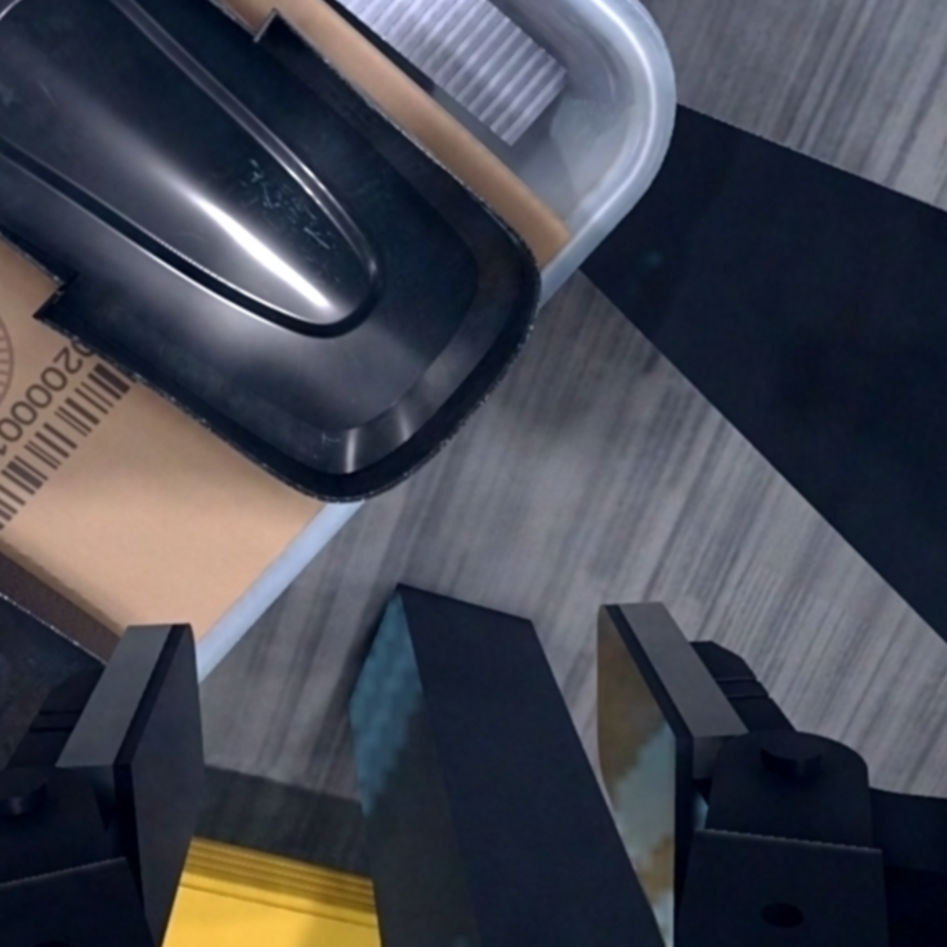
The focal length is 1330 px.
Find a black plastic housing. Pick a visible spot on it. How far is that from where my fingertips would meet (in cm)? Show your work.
Where the fingertips would meet: at (400, 707), depth ≈ 14.9 cm
Black plastic housing: at (187, 163), depth ≈ 52.5 cm
Ahead = object depth - fingertip depth = 52.5 - 14.9 = 37.6 cm
Right of the fingertips ≈ -9.0 cm
Down from the fingertips ≈ -14.0 cm
Distance = sqrt(ahead^2 + right^2 + down^2) = sqrt(37.6^2 + (-9.0)^2 + (-14.0)^2) = 41.1 cm
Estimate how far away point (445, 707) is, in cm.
107.3
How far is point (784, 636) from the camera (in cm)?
134.2
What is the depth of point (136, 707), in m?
0.126
